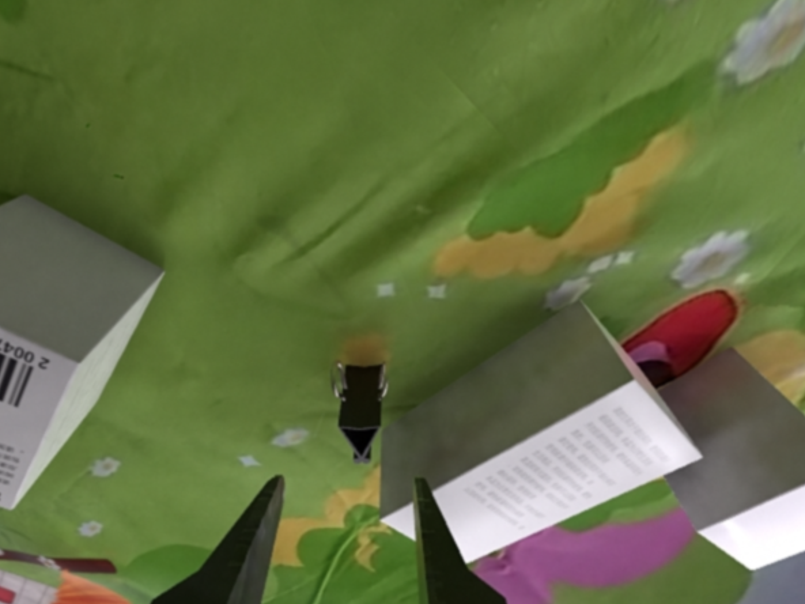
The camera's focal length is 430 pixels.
camera to the black binder clip distance pls
Answer: 130 mm
How much do the fingers need to go left or right to get in line with the spot at pixel x=116, y=333?
Answer: 58 mm left
Camera view: the spot at pixel x=666, y=448 left or right of the gripper?
Answer: right
Forward distance along the gripper's pointing direction, fingertips to the spot at pixel x=666, y=448?
Answer: 9 mm
Is moving up or moving down in the wrist cam view what aims the gripper at the spot at pixel x=116, y=333?
Answer: up
Distance from the jaw tips to the spot at pixel x=116, y=333 along the approach axis?
Answer: 16 mm
